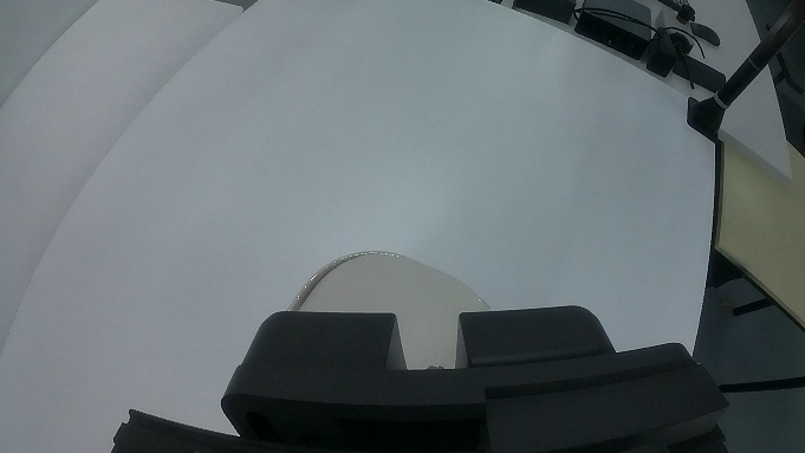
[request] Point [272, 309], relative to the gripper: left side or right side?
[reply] left
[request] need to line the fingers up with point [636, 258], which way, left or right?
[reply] right
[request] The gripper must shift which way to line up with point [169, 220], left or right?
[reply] left
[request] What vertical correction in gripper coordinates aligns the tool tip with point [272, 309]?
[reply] 3.7 inches down
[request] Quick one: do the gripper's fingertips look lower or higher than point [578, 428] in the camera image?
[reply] higher
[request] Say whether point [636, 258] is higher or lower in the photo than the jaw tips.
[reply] higher
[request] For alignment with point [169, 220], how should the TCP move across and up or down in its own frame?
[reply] 12.1 inches left / 1.0 inches down
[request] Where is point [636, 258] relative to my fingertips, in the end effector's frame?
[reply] 9.0 inches right / 3.4 inches down / 8.3 inches forward
